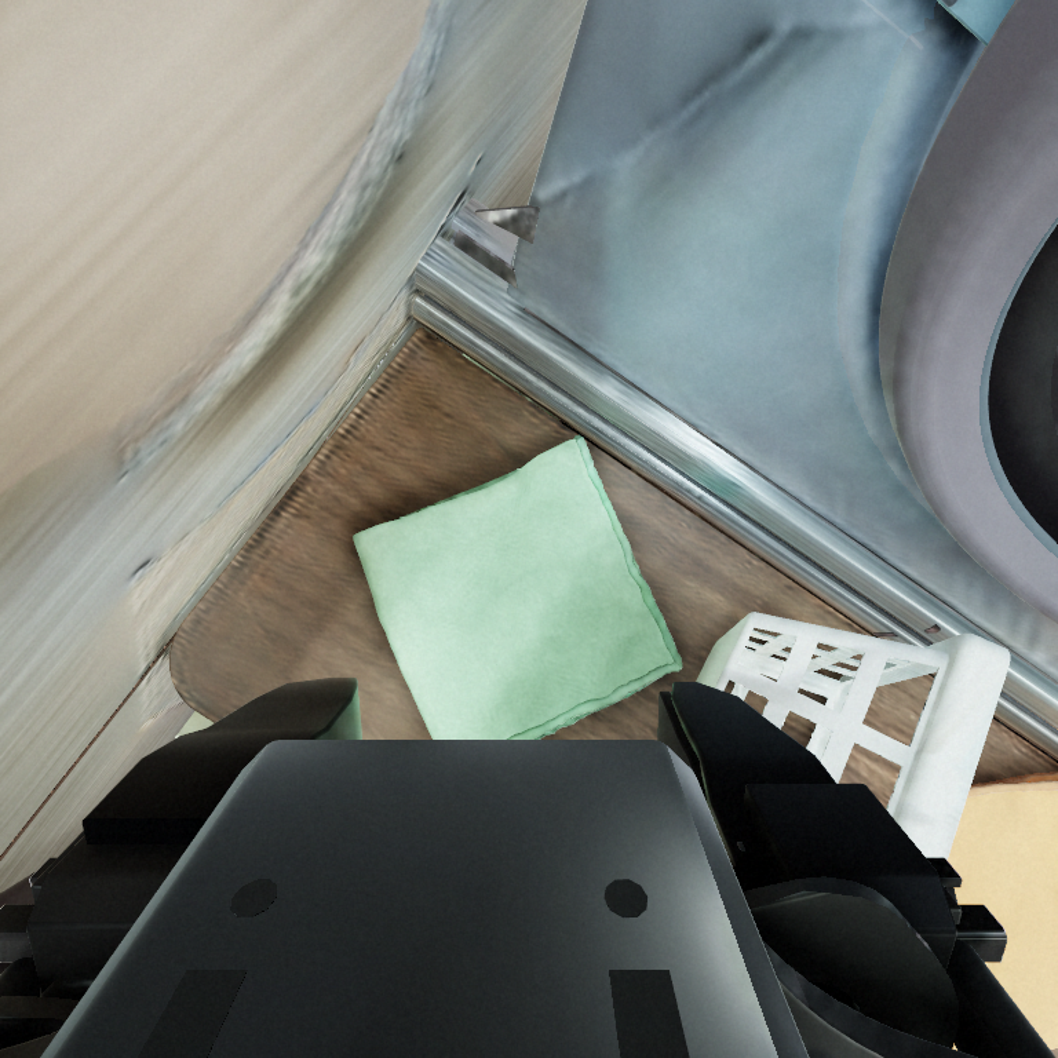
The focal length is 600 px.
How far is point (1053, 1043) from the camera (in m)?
0.246
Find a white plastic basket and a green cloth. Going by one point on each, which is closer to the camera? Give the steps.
White plastic basket: at (965, 664), depth: about 16.8 cm
Green cloth: at (484, 639), depth: about 22.9 cm
Depths: 16.8 < 22.9
Answer: white plastic basket
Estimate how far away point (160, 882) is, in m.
0.055
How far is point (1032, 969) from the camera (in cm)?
24.9
